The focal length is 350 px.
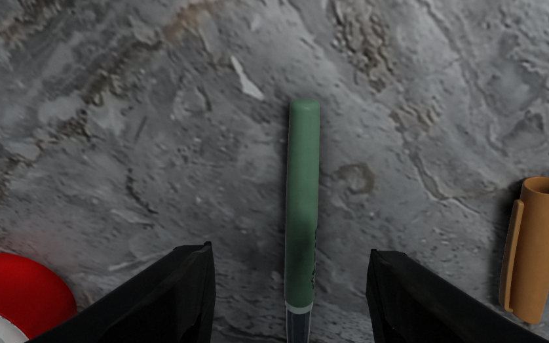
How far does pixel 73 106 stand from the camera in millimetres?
118

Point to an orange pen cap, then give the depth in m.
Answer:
(532, 258), 0.119 m

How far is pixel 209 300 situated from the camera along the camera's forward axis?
7.8 cm

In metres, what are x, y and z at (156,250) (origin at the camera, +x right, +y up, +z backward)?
(-0.047, -0.031, -0.143)

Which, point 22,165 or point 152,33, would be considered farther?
point 22,165

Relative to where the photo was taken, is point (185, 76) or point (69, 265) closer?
point (185, 76)

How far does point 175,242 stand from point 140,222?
1.6 cm

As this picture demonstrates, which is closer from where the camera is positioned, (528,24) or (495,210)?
(528,24)

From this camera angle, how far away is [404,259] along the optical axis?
0.07m

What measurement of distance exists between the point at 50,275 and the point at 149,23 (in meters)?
0.11

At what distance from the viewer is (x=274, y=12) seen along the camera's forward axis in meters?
0.10

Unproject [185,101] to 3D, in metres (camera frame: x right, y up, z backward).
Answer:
(-0.029, 0.023, -0.115)

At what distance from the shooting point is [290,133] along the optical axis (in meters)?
0.11

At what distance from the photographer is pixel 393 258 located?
0.237ft

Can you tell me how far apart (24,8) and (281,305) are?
139 millimetres

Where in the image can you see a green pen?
(301, 132)

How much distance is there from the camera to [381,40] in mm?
102

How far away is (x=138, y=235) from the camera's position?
5.53 inches
